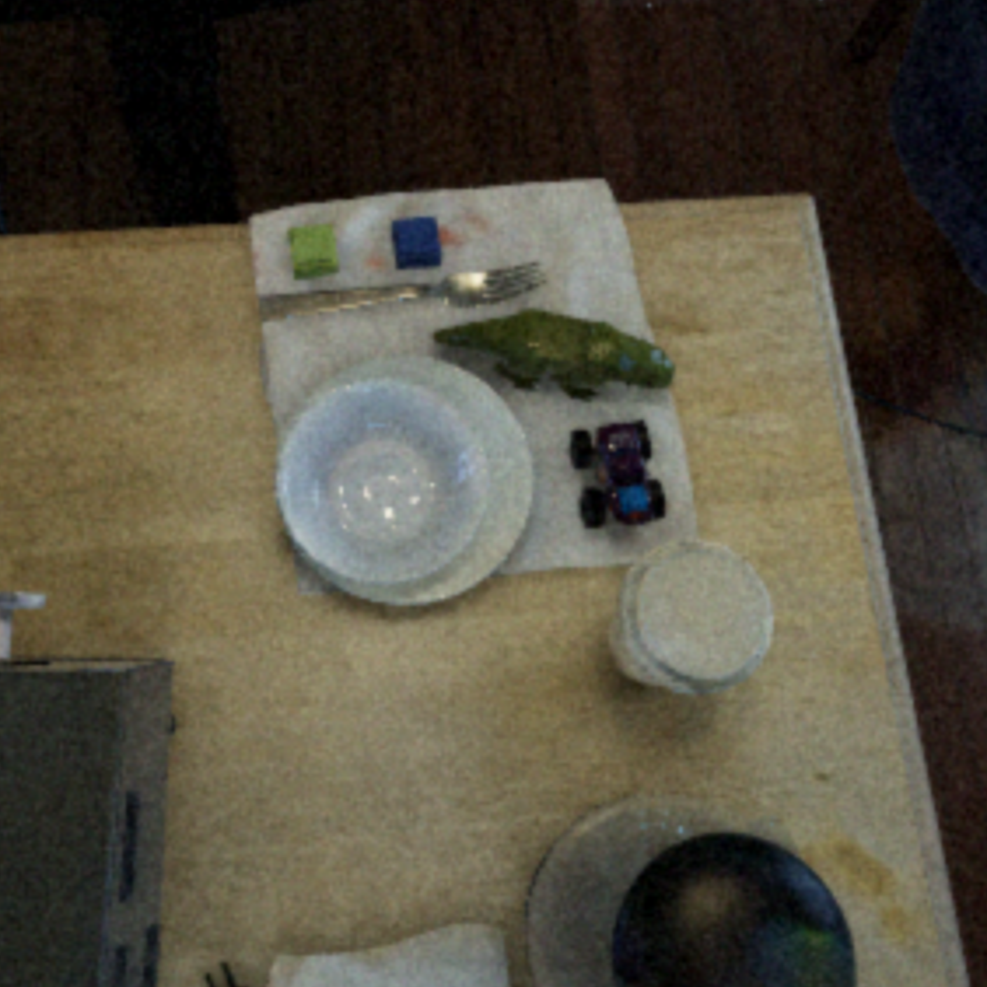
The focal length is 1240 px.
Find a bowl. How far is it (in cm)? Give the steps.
Location: (348, 488)
Endpoints: (276, 481), (490, 481)
Apparent size = 490 - 276 = 214 px
Real size ~ 13.8 cm
Distance = focal length * real size / apparent size = 1240 * 13.8 / 214 = 80.0 cm
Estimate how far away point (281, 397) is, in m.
0.857
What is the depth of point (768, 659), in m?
0.826
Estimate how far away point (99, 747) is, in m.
0.589
